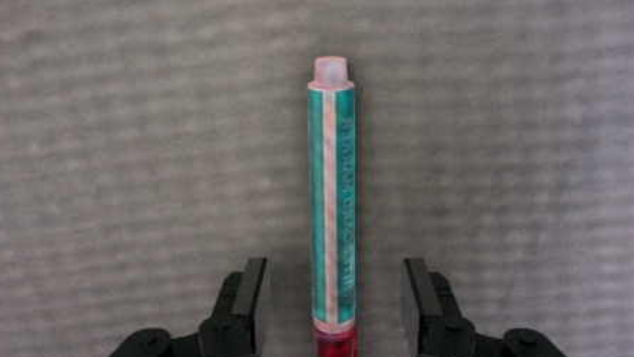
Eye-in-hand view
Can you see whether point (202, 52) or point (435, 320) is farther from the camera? Point (202, 52).
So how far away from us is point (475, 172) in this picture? Around 8.4 in.
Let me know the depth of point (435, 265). Around 9.0 in.
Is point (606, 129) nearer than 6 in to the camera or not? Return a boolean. False
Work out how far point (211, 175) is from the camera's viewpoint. Around 8.5 in.
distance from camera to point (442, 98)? Around 8.0 in.
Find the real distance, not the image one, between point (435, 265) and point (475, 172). Around 1.6 in.
